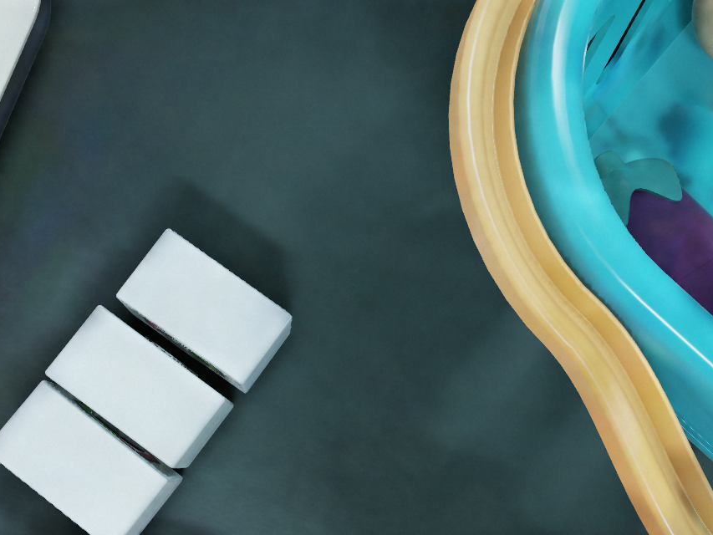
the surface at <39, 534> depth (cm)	26.1
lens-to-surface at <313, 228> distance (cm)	28.0
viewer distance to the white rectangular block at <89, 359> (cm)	23.6
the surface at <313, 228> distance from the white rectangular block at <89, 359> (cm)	7.3
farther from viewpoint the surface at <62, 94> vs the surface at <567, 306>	surface at <62, 94>
